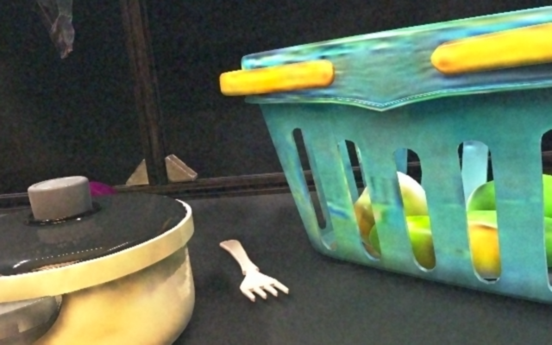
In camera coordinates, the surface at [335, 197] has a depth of two hundred sixty-nine millimetres.
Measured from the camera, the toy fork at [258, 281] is two hundred seventy-six millimetres away.
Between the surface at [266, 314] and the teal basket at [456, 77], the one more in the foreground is the teal basket at [456, 77].
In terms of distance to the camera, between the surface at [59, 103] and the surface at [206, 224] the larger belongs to the surface at [59, 103].
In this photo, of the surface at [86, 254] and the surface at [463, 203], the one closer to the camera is the surface at [86, 254].
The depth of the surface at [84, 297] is one hundred eighty-one millimetres.
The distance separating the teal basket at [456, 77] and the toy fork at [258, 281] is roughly one hundred fifty-eight millimetres.
